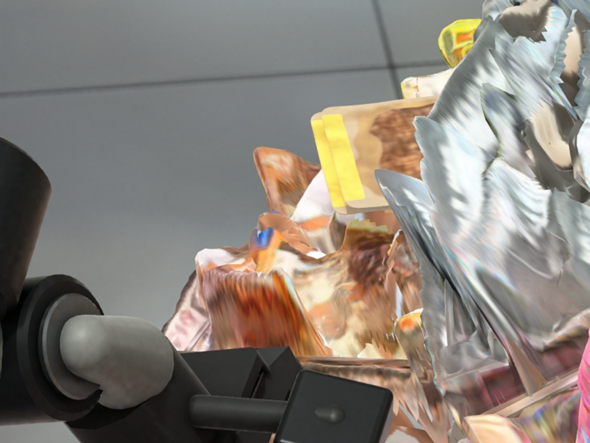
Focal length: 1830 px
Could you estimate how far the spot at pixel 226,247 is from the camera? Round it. 98 centimeters
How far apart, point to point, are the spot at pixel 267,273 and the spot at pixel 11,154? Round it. 22 centimeters
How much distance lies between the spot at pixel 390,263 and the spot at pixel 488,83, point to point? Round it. 26 centimeters
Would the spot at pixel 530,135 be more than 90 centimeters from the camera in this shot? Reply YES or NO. NO
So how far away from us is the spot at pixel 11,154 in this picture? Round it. 69 centimeters
